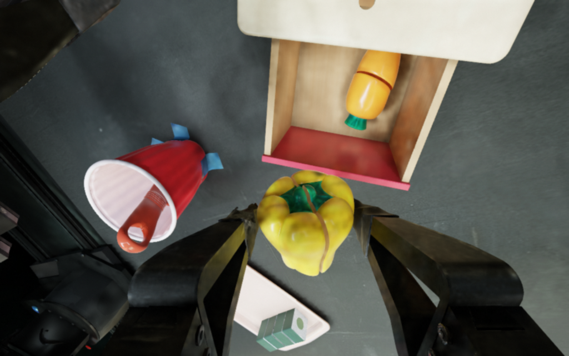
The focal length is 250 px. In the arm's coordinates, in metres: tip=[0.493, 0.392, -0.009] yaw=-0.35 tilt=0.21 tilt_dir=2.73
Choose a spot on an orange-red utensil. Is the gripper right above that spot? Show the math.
Orange-red utensil: pixel (150, 211)
Going straight down, the gripper lands at: (308, 193)
Gap right in the image ≈ -0.134 m
Gap up in the image ≈ -0.038 m
Image right, in the arm's axes = (cos(yaw), sin(yaw)) = (cos(-0.35), sin(-0.35)) = (0.939, -0.343)
Image up, in the arm's axes = (-sin(yaw), cos(yaw)) = (0.343, 0.939)
Move = gap right × image right + gap up × image up = -0.134 × (0.939, -0.343) + (-0.038) × (0.343, 0.939) = (-0.139, 0.010) m
Goal = tip + move = (0.493, 0.392) + (-0.139, 0.010) = (0.354, 0.402) m
Distance to move = √((-0.139)² + 0.010²) = 0.139 m
Lined up (within 0.02 m)? 0.139 ≥ 0.02, so no
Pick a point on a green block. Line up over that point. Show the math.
Green block: pixel (282, 338)
Going straight down, the gripper lands at: (308, 193)
Gap right in the image ≈ -0.049 m
Gap up in the image ≈ -0.363 m
Image right, in the arm's axes = (cos(yaw), sin(yaw)) = (cos(-0.35), sin(-0.35)) = (0.939, -0.343)
Image up, in the arm's axes = (-sin(yaw), cos(yaw)) = (0.343, 0.939)
Move = gap right × image right + gap up × image up = -0.049 × (0.939, -0.343) + (-0.363) × (0.343, 0.939) = (-0.171, -0.324) m
Goal = tip + move = (0.493, 0.392) + (-0.171, -0.324) = (0.322, 0.068) m
Distance to move = √((-0.171)² + (-0.324)²) = 0.366 m
Lined up before the move (within 0.02 m)? 0.366 ≥ 0.02, so no
